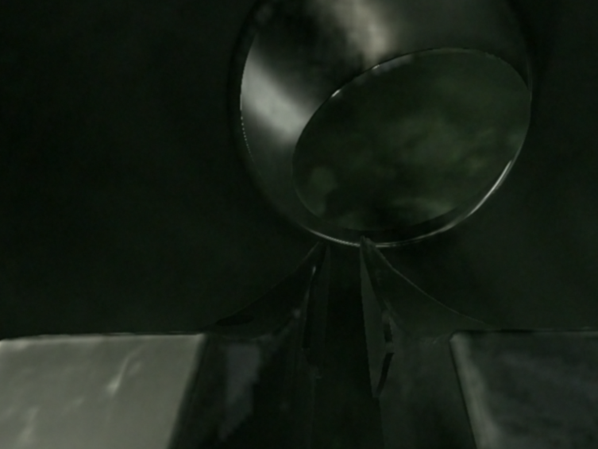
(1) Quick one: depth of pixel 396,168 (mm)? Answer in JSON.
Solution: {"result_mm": 194}
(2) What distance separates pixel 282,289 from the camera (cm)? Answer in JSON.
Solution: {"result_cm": 8.9}
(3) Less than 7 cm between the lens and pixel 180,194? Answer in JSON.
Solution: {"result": false}
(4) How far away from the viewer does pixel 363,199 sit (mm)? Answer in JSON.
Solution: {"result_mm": 218}
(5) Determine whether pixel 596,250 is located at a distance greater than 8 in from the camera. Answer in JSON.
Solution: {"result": false}
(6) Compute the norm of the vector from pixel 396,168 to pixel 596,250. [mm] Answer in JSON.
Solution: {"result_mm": 118}
